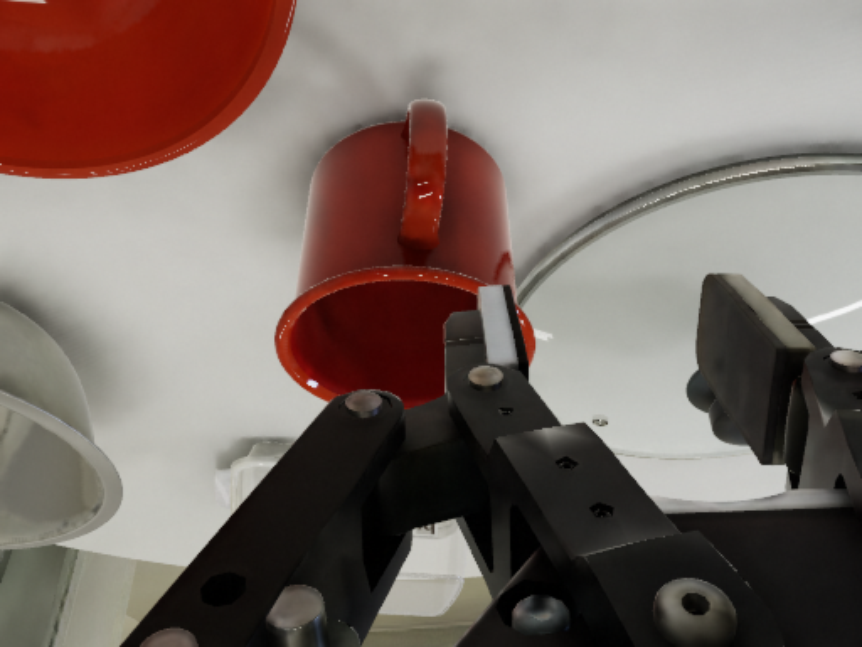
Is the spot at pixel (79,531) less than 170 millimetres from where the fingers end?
No.
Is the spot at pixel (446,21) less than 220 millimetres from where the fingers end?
Yes.
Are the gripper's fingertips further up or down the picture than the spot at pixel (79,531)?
Up.
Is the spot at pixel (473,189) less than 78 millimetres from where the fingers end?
No.
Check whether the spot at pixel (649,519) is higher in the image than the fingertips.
No.
